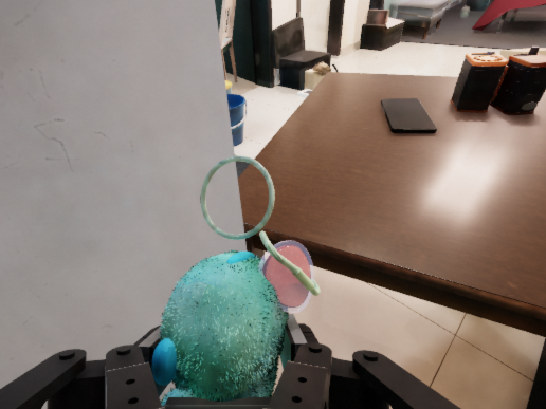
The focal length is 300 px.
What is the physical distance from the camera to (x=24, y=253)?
0.196 meters

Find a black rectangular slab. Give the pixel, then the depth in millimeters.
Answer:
(406, 112), 675 millimeters

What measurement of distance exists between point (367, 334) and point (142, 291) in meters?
0.964

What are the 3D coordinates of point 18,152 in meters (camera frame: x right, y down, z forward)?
(-0.160, -0.032, 0.170)

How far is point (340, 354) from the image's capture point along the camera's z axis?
1017 millimetres

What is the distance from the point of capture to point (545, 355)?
1.017m

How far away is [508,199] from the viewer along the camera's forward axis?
1.500ft

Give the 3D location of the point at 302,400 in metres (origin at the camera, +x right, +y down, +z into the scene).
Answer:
(0.006, 0.048, 0.076)

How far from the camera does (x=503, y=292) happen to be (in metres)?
0.341

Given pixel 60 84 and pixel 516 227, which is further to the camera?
pixel 516 227

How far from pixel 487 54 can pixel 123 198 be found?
2.509 ft

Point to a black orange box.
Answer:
[486, 80]

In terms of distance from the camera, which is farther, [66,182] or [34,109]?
[66,182]

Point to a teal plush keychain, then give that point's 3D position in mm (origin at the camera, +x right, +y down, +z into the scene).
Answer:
(225, 339), at (-18, 49, 109)

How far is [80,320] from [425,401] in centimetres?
27.8

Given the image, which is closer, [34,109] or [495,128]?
[34,109]

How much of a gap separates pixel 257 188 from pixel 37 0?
1.215ft

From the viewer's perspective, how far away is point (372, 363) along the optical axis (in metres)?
0.106

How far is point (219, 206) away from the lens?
337mm

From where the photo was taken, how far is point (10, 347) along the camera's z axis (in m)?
0.214
